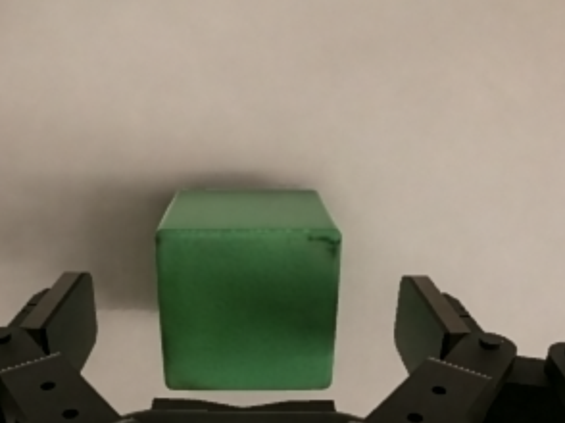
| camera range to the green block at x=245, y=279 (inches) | 5.4 |
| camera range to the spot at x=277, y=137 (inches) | 6.9 |
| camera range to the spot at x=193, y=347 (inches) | 5.5 |
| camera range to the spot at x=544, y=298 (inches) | 7.8 |
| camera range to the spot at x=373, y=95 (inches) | 6.8 |
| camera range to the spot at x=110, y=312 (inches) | 7.4 |
